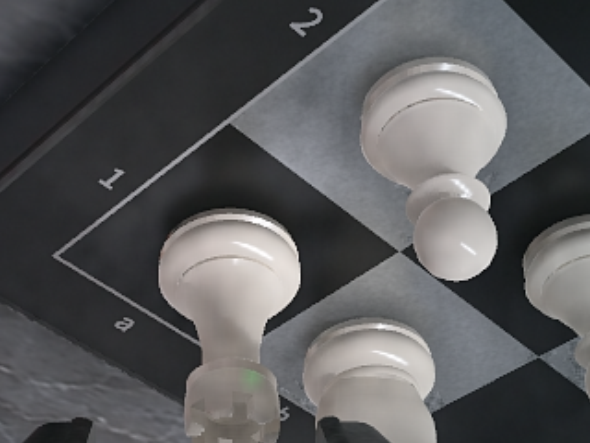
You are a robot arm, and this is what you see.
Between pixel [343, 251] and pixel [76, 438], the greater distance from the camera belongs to pixel [343, 251].
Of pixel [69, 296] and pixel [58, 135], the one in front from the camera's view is pixel [58, 135].
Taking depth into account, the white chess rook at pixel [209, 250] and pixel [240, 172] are 0.010 m apart.
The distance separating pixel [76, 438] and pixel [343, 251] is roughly 0.049 m.
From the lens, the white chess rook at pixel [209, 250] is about 0.139 m away.
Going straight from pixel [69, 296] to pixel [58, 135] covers 0.029 m.
